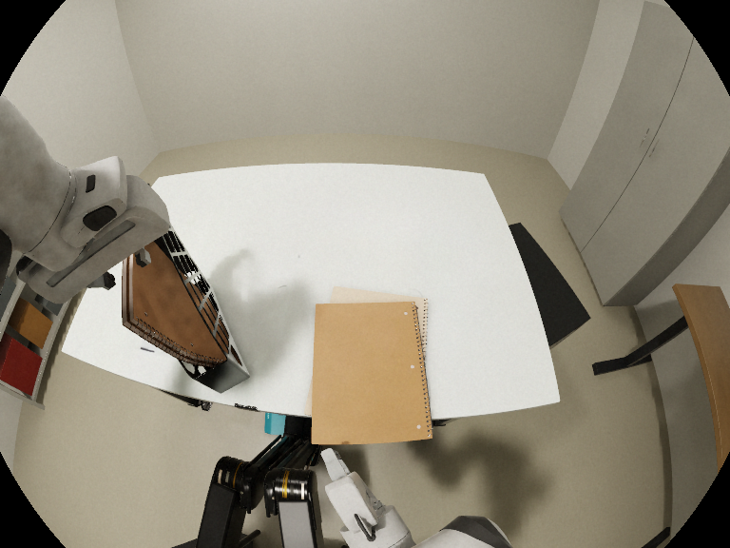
Q1. Need depth of the spiral notebook seen at 355,298 from the camera. Measure in inches.
A1. ~22 inches

Q2. Let me check the distance from the spiral notebook seen at 355,298 to the brown spiral book seen at 377,387. Measure in inches.
A2. ~7 inches

Q3. What is the distance between the camera and the surface at 271,250? Measure in inches.
A3. ~25 inches

Q4. depth of the brown spiral book seen at 377,387
Measure in inches.
A4. ~18 inches

Q5. When you look at this picture and think about how far things are from the camera, which would you say is nearer, the black book holder seen at 220,374 or the surface at 618,288?
A5. the black book holder seen at 220,374

